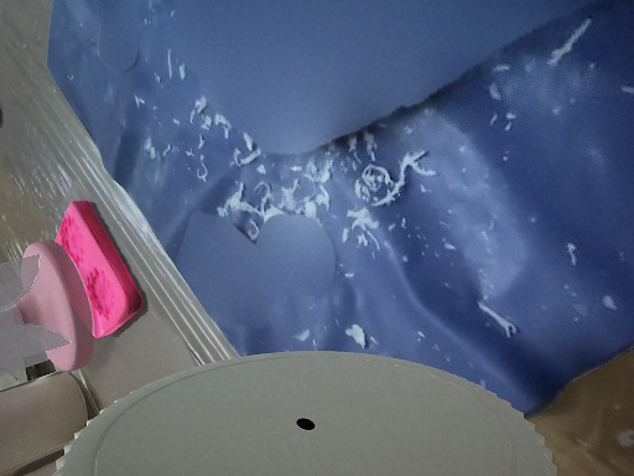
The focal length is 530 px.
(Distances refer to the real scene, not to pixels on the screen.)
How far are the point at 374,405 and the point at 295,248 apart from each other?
0.412 feet

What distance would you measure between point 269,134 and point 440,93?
0.265 ft

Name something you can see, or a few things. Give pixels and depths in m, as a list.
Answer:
- bright pink block [79, 243]: 0.340 m

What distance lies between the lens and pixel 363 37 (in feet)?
0.63

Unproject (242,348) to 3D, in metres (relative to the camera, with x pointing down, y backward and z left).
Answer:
(0.055, -0.264, 0.037)

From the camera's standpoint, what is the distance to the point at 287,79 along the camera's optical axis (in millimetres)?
218

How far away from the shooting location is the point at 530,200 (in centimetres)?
16.3

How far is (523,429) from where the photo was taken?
99 mm

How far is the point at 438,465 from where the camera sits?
8.7 centimetres

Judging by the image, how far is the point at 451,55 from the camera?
17.2 cm

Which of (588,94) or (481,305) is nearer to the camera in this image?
(588,94)

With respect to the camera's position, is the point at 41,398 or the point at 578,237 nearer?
the point at 578,237

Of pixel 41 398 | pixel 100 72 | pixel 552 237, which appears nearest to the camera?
pixel 552 237

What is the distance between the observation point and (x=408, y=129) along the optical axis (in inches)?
7.33

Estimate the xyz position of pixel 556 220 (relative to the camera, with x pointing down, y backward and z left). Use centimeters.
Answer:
(-0.5, -15.9, -7.1)

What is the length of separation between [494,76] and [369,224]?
69mm

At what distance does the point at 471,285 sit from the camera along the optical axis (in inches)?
7.08

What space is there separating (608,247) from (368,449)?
100mm
